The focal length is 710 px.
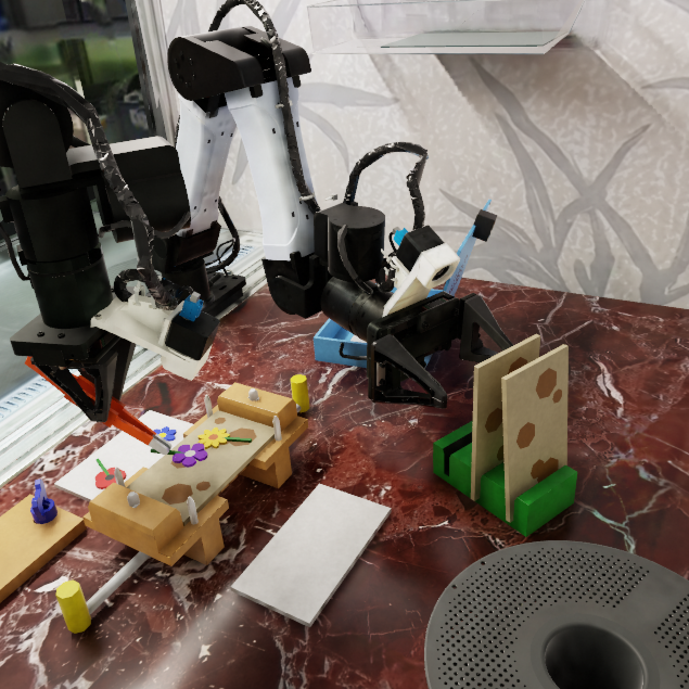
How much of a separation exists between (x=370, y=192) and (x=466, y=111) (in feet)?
0.683

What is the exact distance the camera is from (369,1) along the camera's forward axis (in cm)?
101.6

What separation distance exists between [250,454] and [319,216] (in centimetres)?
24.5

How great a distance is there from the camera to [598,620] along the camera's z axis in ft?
1.514

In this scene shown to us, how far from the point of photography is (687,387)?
0.793 metres

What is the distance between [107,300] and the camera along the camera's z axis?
1.825 ft

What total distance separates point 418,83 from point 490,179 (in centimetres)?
17.7

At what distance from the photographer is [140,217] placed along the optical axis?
0.433m

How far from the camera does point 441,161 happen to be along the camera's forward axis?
108.2 cm

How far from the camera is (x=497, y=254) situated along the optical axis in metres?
1.109

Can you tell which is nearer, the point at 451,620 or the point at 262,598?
the point at 451,620

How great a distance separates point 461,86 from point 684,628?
78.3 centimetres

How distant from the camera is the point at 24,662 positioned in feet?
1.748

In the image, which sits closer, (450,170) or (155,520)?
(155,520)

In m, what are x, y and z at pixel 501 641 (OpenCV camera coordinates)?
(0.097, 0.185, 0.452)

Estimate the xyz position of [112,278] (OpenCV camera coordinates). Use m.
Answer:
(-0.383, -0.109, 1.155)
